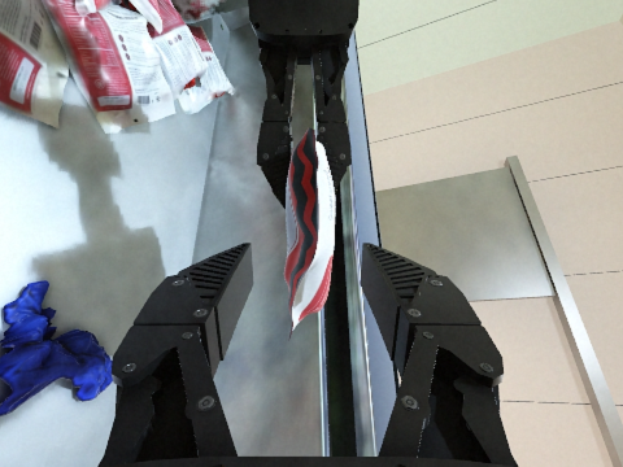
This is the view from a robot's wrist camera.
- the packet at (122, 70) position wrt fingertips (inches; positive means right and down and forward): (-9.8, -6.4, 10.5)
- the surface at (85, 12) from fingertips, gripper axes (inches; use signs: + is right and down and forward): (-10.5, -8.6, 9.4)
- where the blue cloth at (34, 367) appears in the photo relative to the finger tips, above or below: below
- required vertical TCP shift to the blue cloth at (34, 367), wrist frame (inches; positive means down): 4.8
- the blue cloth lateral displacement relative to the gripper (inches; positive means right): -9.6
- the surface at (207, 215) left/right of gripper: left
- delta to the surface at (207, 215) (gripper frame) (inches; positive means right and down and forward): (-7.2, 2.2, 13.1)
